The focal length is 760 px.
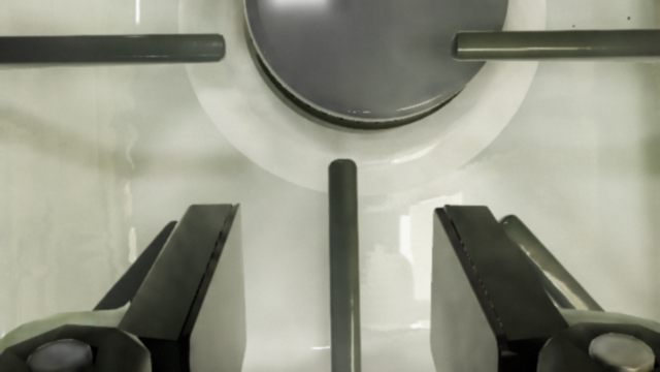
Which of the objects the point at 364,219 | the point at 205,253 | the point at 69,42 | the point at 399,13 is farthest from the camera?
the point at 364,219

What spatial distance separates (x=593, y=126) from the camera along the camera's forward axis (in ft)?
0.704

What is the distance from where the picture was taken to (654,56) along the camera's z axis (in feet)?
0.534

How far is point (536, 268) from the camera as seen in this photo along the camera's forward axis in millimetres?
157

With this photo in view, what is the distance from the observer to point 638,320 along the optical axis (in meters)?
0.072

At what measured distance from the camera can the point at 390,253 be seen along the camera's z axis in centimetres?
20.9

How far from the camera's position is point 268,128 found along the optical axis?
20.6cm

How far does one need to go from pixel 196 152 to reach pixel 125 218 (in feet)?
0.088

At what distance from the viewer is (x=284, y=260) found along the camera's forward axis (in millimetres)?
209

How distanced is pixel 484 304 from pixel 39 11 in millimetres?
166

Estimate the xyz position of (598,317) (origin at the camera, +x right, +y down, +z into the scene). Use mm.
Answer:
(26, 13, 73)

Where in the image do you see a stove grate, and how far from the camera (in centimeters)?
(96, 45), 15.9 centimeters

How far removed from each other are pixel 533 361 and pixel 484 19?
13.8 cm

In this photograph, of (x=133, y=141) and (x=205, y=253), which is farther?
(x=133, y=141)

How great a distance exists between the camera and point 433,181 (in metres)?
0.209

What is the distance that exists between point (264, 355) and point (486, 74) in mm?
99

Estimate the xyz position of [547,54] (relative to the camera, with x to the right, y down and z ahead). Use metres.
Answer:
(0.046, -0.028, 0.161)

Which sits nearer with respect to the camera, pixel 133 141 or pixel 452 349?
pixel 452 349
